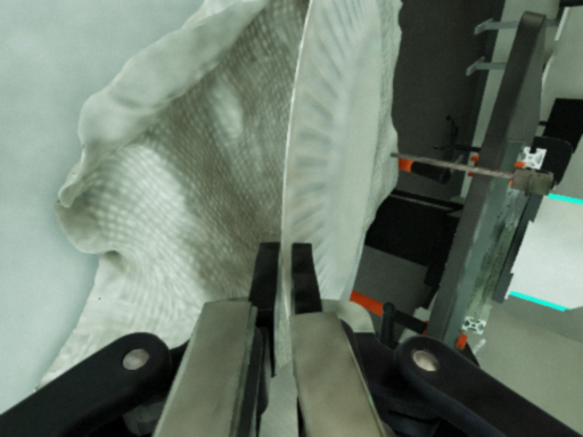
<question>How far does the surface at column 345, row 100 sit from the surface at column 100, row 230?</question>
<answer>11.1 centimeters</answer>
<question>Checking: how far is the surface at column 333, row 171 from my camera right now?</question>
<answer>12.1 centimeters</answer>
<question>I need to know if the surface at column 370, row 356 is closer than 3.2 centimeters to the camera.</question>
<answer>no</answer>
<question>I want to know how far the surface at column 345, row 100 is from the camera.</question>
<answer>12.1 centimeters</answer>
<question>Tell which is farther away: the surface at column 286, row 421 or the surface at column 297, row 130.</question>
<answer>the surface at column 286, row 421</answer>
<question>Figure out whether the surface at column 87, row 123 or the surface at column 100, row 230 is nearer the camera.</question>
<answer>the surface at column 87, row 123</answer>
